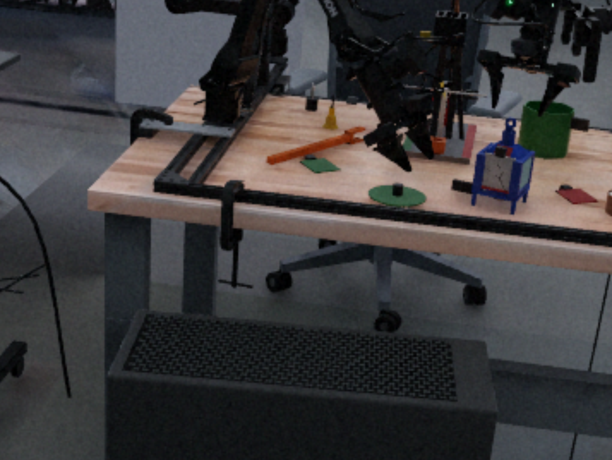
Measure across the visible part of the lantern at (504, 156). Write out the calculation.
Actual size ≈ 10.1 cm
Opposite edges: (478, 151), (532, 162)
Size in pixels = √((532 - 478)² + (162 - 151)²) = 55 px
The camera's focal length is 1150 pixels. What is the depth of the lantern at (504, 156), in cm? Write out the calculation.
Distance from the camera = focal length × actual size / size in pixels = 1150 × 10.1 / 55 = 211.2 cm
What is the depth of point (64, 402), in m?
2.968
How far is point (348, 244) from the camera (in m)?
3.675
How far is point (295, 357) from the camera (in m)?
1.868
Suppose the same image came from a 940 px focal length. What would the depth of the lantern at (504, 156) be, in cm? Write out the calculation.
Distance from the camera = focal length × actual size / size in pixels = 940 × 10.1 / 55 = 172.6 cm
